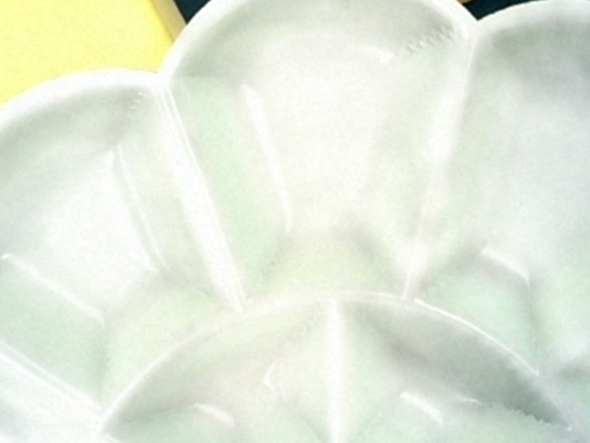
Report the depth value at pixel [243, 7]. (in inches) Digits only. 5.5
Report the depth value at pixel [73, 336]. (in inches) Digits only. 5.8
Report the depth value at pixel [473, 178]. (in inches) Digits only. 5.6
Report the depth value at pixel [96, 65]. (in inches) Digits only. 8.5
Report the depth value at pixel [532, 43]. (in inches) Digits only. 5.5
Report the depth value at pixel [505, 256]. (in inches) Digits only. 5.8
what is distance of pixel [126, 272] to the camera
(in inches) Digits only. 6.0
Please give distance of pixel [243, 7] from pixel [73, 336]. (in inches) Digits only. 2.4
